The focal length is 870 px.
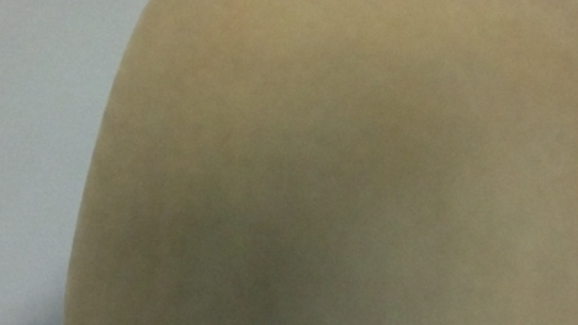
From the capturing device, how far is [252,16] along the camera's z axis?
0.085 metres

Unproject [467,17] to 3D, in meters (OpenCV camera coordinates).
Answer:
(0.017, -0.014, 0.084)

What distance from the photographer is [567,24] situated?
85mm

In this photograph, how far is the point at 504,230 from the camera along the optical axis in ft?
0.252

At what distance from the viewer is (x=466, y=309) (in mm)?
75

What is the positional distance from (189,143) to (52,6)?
23.7 cm

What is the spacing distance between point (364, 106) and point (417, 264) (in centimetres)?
1.6

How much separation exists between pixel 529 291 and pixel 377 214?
0.015 m

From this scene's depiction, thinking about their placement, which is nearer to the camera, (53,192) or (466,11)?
(466,11)

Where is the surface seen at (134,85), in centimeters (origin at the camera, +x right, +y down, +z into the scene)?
(-1.5, -0.8, 8.8)

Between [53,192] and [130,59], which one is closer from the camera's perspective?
[130,59]

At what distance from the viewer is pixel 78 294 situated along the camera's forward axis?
8.6 centimetres

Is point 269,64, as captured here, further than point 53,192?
No

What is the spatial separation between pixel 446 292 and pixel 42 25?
0.251 m

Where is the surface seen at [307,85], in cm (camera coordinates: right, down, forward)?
(0.2, -0.7, 8.2)

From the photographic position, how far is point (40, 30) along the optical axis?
0.981 ft

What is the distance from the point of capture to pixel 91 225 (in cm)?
8.7

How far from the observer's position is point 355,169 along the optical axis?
79 mm

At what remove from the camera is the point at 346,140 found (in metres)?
0.080
